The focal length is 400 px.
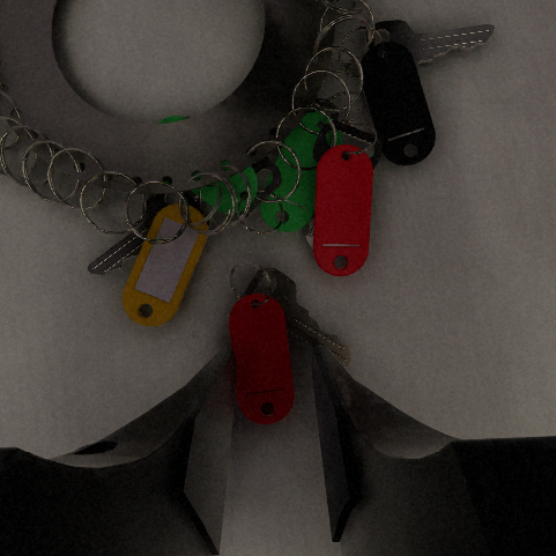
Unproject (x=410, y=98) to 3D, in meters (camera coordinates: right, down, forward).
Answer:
(0.053, -0.071, 0.157)

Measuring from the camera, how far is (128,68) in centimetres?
16.8

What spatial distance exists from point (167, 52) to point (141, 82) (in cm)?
1.7

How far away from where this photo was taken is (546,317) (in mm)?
157

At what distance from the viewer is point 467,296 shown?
158 millimetres

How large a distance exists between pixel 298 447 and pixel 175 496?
0.083m

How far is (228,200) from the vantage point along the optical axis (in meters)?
0.155

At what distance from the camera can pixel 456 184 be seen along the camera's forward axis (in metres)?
0.162

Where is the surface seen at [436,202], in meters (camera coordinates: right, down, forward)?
(0.064, -0.030, 0.161)

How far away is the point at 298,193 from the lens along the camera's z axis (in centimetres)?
15.7

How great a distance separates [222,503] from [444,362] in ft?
0.315

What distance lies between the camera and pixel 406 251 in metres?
0.160

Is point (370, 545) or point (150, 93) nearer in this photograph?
point (370, 545)

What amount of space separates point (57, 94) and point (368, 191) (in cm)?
12.6

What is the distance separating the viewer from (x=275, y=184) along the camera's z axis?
0.510 feet

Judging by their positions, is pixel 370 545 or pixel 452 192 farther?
pixel 452 192

